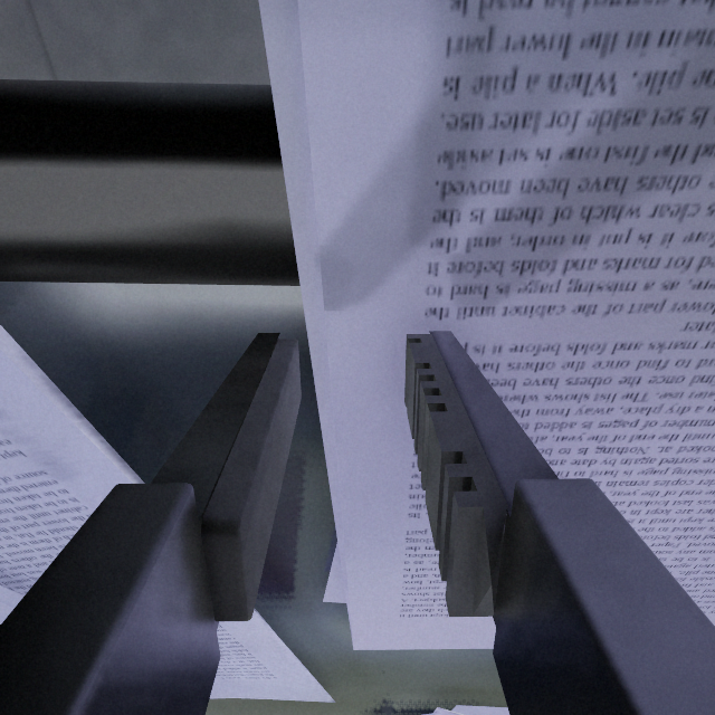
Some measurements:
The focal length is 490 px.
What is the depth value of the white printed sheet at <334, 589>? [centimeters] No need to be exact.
Looking through the camera, the white printed sheet at <334, 589> is about 18 centimetres away.

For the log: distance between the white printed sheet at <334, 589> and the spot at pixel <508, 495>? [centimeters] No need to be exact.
Measured in 3D, the distance from the white printed sheet at <334, 589> to the spot at pixel <508, 495> is 16 centimetres.

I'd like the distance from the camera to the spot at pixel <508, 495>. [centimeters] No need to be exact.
Along the camera's viewing axis, the spot at pixel <508, 495> is 4 centimetres out.

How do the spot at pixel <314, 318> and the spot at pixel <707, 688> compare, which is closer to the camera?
Between the spot at pixel <314, 318> and the spot at pixel <707, 688>, the lens is nearest to the spot at pixel <707, 688>.

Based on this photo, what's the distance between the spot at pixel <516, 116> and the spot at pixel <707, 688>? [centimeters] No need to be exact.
The segment joining the spot at pixel <516, 116> and the spot at pixel <707, 688> has a length of 7 centimetres.

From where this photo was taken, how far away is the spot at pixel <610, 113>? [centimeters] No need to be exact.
The distance from the camera to the spot at pixel <610, 113> is 7 centimetres.

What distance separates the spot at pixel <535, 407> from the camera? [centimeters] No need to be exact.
The distance from the camera to the spot at pixel <535, 407> is 11 centimetres.

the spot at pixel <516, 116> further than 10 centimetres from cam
no

